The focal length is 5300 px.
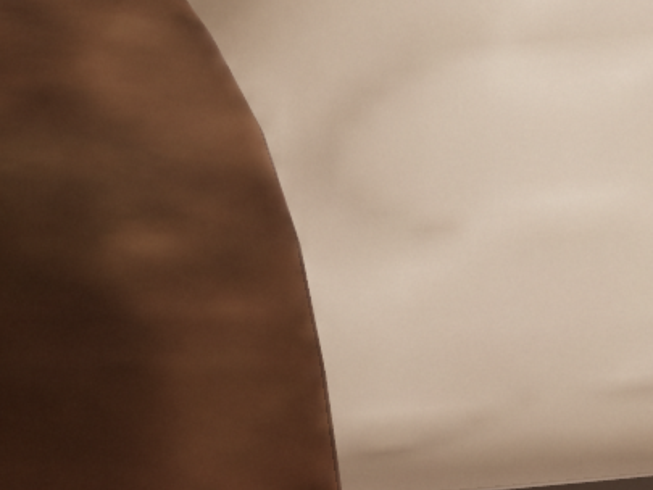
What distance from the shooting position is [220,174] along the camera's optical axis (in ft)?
2.875

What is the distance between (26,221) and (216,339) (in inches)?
1.72

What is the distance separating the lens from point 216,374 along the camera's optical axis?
828 mm

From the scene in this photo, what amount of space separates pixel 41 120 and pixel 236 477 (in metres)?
0.105

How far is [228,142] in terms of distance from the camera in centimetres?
88.6

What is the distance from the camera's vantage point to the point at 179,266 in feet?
2.794

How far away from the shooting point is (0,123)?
88.7 cm

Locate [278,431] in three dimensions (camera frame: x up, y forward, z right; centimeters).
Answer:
(-2.9, 81.8, -0.7)

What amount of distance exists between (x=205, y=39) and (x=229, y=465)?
5.18 inches

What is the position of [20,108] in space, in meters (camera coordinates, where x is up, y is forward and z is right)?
(0.023, 0.893, -0.052)

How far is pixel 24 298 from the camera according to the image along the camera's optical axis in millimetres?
841

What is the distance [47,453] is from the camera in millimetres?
809

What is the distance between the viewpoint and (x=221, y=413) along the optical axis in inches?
32.29

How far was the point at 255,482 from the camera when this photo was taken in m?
0.807

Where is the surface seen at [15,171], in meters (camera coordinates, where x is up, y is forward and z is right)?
(0.012, 0.874, -0.051)
